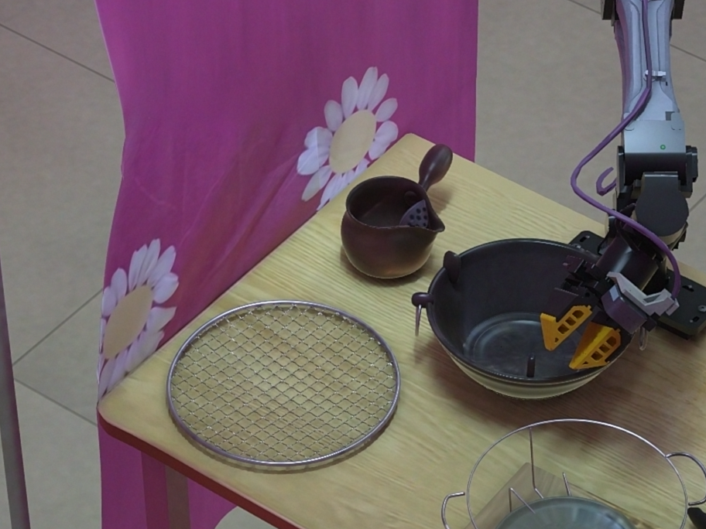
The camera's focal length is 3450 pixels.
From the lens, the round wire grill at (x=218, y=451) is about three hundred eighty-one centimetres away.
The brown side handle teapot at (x=398, y=217) has a depth from the camera of four hundred eight centimetres.
In this image, the depth of the spot at (x=578, y=32) is roughly five hundred fifty-four centimetres.
From the camera's viewpoint, the farther of the spot at (x=22, y=107) and the spot at (x=403, y=506) is the spot at (x=22, y=107).
Of the spot at (x=572, y=408) and the spot at (x=532, y=65), the more remote from the camera is the spot at (x=532, y=65).
Relative to the camera, the spot at (x=232, y=395) sits at a depth of three hundred eighty-nine centimetres.
The spot at (x=519, y=506) sits three hundred seventy-three centimetres from the camera.
